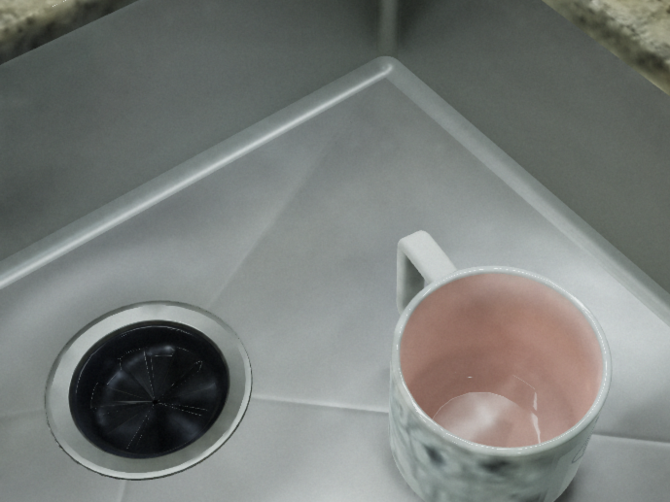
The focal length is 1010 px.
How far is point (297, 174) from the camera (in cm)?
64.5
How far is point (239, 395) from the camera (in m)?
0.559
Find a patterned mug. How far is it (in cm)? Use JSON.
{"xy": [496, 358], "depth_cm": 55.1}
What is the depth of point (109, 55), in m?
0.537
